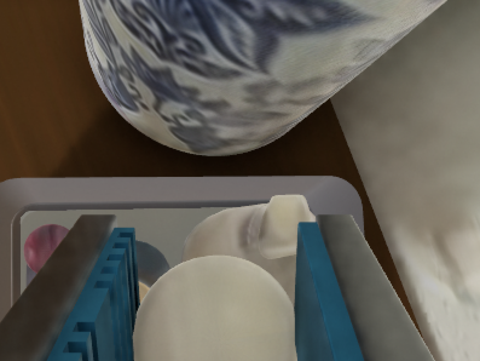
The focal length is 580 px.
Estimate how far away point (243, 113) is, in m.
0.12
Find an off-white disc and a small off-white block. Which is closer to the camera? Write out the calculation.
Off-white disc: pixel (190, 326), depth ≈ 9.4 cm
Small off-white block: pixel (287, 221), depth ≈ 15.6 cm
Compare the depths: 9.4 < 15.6
Closer to the camera: off-white disc
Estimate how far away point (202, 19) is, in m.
0.09
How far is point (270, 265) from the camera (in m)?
0.16
